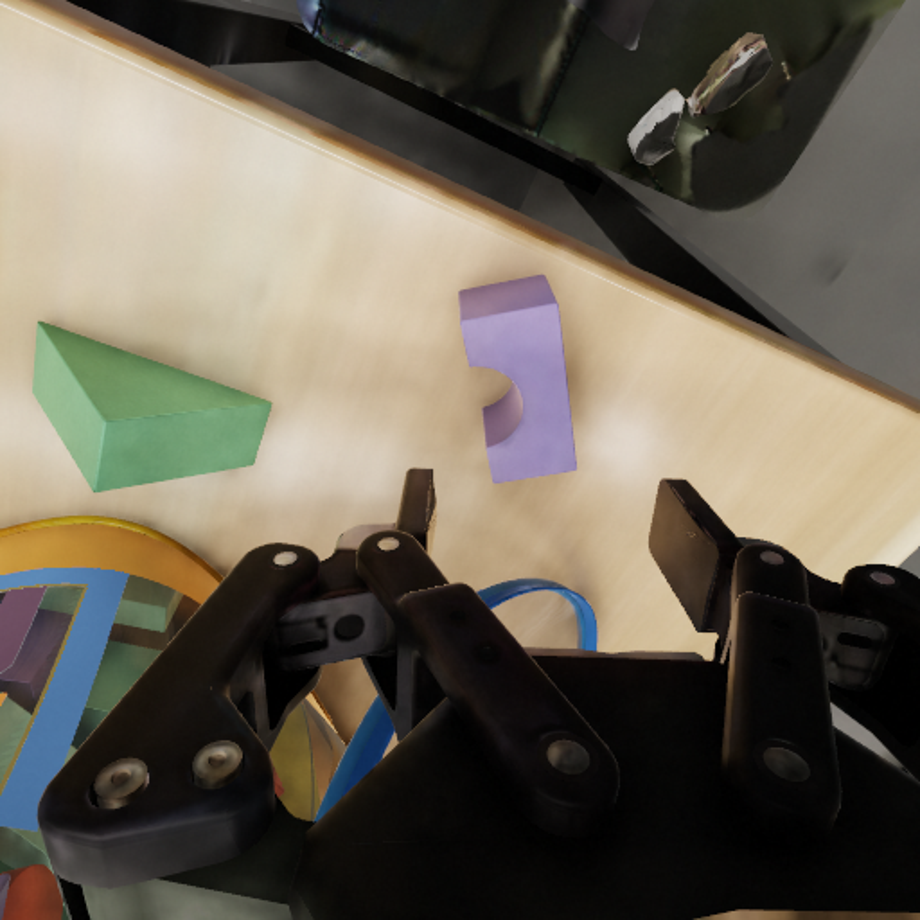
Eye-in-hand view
L/R of the green block at (175, 414) w.r.t. gripper: Left.
L/R of point (466, 513) w.r.t. gripper: Left.
L/R of point (202, 83) w.r.t. gripper: Left.
L/R of point (424, 306) w.r.t. gripper: Left.
fingertips to the purple block at (529, 335) along approach axis: 8.1 cm.
fingertips to the green block at (175, 414) along approach axis: 9.2 cm.
